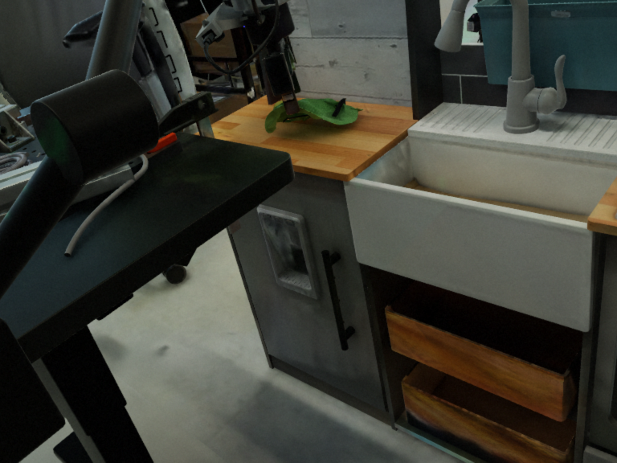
**the depth at the grey tap near (522, 58)?**
The grey tap near (522, 58) appears at a camera distance of 79.3 centimetres.

**How far apart are the tap lever near (558, 100) and the grey cable near (77, 237) in real space, point to point?**
Going straight from the tap lever near (558, 100) to the grey cable near (77, 237) covers 63.8 centimetres.

**The grey cable near (77, 237) is it farther from camera than the green towel near (334, 114)? Yes or no?**
No

**Estimate the camera's range to the tap lever near (558, 100).**
The tap lever near (558, 100) is at a depth of 79.1 centimetres.

**Range to the spot at (63, 64)?**
The camera is separated from the spot at (63, 64) by 204.7 centimetres.

**Figure out whether the spot at (169, 402) or the spot at (451, 440) is nearer the camera.**
For the spot at (451, 440) versus the spot at (169, 402), closer to the camera is the spot at (451, 440).

**How far apart are the spot at (169, 402) and the green towel near (334, 114) in real space, point to point?**
The actual distance between the spot at (169, 402) and the green towel near (334, 114) is close to 76.6 centimetres.

**The spot at (372, 110) is it farther from camera than the spot at (597, 80)? Yes or no?**
Yes

